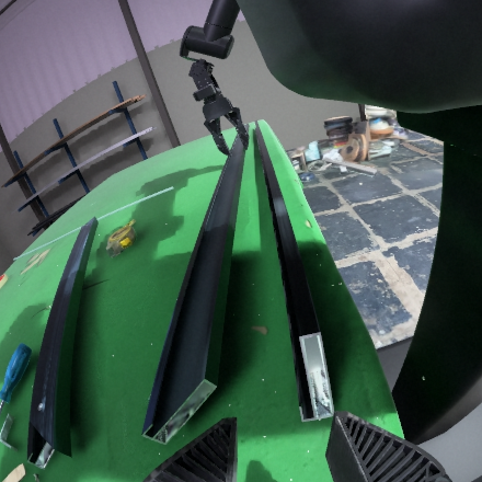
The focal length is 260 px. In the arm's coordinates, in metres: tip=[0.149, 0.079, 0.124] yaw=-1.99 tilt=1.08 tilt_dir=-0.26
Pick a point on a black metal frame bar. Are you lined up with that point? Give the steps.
Black metal frame bar: at (195, 341)
Going straight down, the gripper lands at: (304, 459)
Error right in the picture ≈ -0.069 m
Error up in the picture ≈ 0.089 m
Picture right, in the arm's axes = (cos(yaw), sin(yaw)) = (cos(-1.99), sin(-1.99)) = (-0.407, -0.913)
Picture up, in the arm's axes = (-sin(yaw), cos(yaw)) = (0.913, -0.407)
Move = error right * picture right + error up * picture up = -0.069 * (-0.407, -0.913) + 0.089 * (0.913, -0.407) = (0.109, 0.027) m
Goal = tip + move = (0.149, 0.079) + (0.109, 0.027) = (0.258, 0.106) m
Distance to move = sqrt(0.109^2 + 0.027^2) = 0.112 m
Lined up (within 0.02 m)? 0.112 >= 0.02, so no
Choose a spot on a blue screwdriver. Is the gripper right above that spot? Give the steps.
Blue screwdriver: at (20, 368)
Going straight down, the gripper lands at: (304, 459)
Error right in the picture ≈ -0.366 m
Error up in the picture ≈ 0.074 m
Picture right, in the arm's axes = (cos(yaw), sin(yaw)) = (cos(-1.99), sin(-1.99)) = (-0.407, -0.913)
Picture up, in the arm's axes = (-sin(yaw), cos(yaw)) = (0.913, -0.407)
Move = error right * picture right + error up * picture up = -0.366 * (-0.407, -0.913) + 0.074 * (0.913, -0.407) = (0.217, 0.304) m
Goal = tip + move = (0.149, 0.079) + (0.217, 0.304) = (0.366, 0.383) m
Distance to move = sqrt(0.217^2 + 0.304^2) = 0.374 m
Lined up (within 0.02 m)? 0.374 >= 0.02, so no
